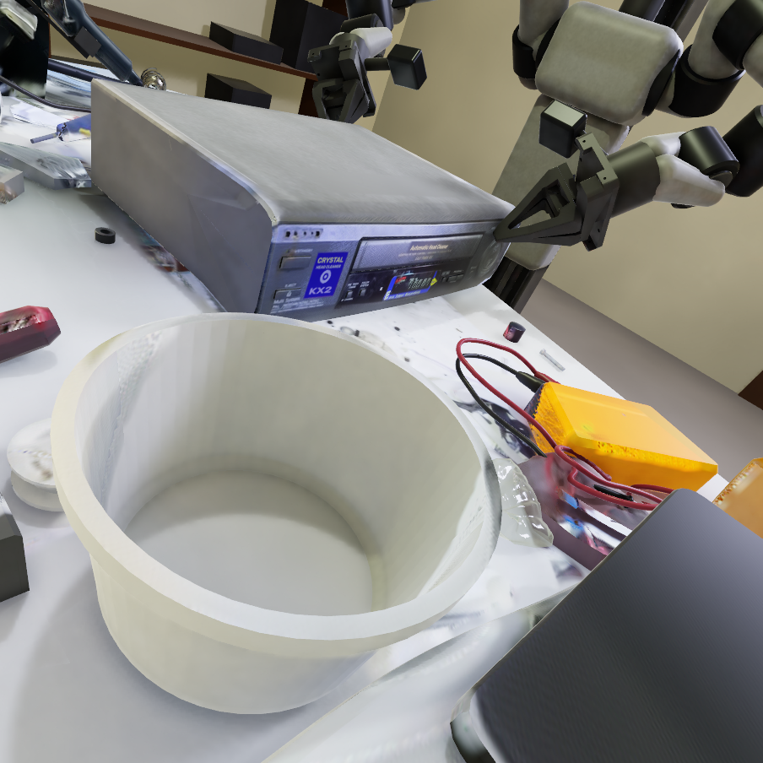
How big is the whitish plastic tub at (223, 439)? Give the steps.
Actual size ≈ 15.1 cm
Edges: (214, 313), (349, 678)
Size in pixels = √((349 − 214)² + (678 − 313)²) = 389 px
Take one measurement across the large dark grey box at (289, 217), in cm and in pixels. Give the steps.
Actual size ≈ 42.1 cm
Edges: (93, 183), (503, 255)
Size in pixels = √((503 − 93)² + (255 − 183)²) = 416 px
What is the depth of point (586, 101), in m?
0.864
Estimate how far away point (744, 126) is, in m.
0.474
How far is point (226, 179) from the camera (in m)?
0.344
